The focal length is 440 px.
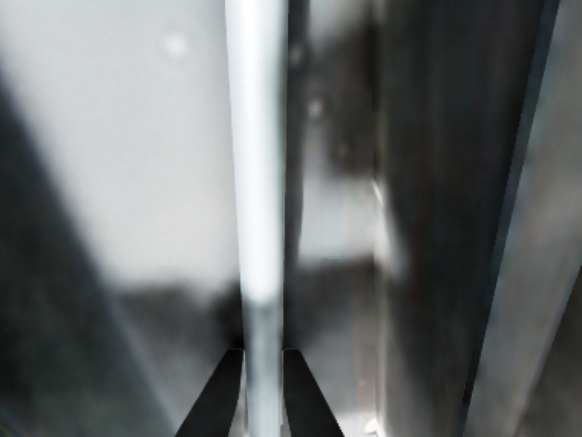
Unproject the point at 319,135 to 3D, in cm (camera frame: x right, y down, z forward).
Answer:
(0.5, -1.5, 7.8)

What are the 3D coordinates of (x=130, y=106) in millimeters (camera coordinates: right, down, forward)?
(-25, -17, 67)

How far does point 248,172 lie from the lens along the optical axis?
2.73 inches

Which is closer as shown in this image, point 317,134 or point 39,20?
point 39,20

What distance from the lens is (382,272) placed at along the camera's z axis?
96 mm

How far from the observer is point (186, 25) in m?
0.06

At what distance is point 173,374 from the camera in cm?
10.3

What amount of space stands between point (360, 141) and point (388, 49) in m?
0.02

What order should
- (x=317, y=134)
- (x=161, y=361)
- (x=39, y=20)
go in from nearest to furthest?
(x=39, y=20) → (x=317, y=134) → (x=161, y=361)

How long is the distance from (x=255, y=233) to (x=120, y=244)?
0.084ft

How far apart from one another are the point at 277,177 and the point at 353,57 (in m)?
0.02

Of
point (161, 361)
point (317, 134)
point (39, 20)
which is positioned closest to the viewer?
point (39, 20)

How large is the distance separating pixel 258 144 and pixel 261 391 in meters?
0.06

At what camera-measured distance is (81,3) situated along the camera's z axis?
0.190 ft

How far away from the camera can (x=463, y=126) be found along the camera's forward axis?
0.05 m

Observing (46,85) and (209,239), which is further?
(209,239)

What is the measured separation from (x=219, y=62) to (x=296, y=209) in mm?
31

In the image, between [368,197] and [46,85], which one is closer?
[46,85]

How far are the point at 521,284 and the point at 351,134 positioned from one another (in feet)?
0.15

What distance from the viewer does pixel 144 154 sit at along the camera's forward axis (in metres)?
0.07

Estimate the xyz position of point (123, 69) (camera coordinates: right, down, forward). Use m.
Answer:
(-0.025, -0.022, 0.064)

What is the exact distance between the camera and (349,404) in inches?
5.08

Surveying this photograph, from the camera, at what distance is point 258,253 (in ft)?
0.26
